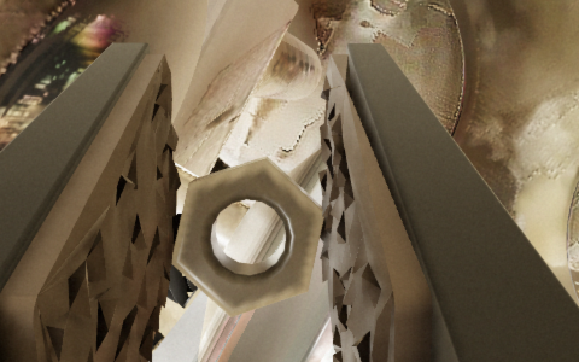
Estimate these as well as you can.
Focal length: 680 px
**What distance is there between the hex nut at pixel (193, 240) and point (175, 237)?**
0.004 m

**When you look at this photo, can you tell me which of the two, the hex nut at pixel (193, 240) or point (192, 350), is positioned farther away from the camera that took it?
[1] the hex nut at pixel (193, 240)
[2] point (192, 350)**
2

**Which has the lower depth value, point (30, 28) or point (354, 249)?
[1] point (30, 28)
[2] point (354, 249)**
2

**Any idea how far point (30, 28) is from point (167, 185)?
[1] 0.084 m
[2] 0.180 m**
1

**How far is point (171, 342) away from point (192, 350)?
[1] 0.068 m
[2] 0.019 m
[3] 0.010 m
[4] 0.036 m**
4

